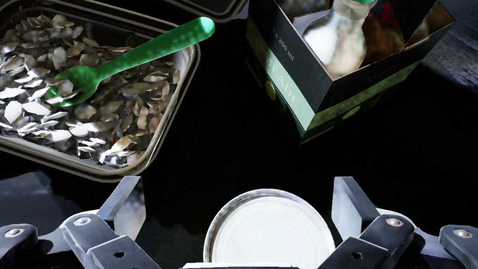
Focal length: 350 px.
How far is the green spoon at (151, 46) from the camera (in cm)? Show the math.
Actual span: about 12.5 cm
Edge pixels: (73, 86), (209, 18)
Apparent span = sqrt((209 - 73)^2 + (86 - 18)^2) = 152 px
Distance from the camera = focal length * actual span / apparent span = 350 * 12.5 / 152 = 28.8 cm
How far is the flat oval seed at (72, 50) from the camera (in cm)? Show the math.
Actual span: about 1.7 cm
Edge pixels: (66, 54), (84, 45)
Apparent span = sqrt((84 - 66)^2 + (54 - 45)^2) = 20 px
Distance from the camera = focal length * actual span / apparent span = 350 * 1.7 / 20 = 29.8 cm
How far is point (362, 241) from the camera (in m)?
0.096
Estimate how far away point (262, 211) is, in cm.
24.2
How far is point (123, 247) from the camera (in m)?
0.093
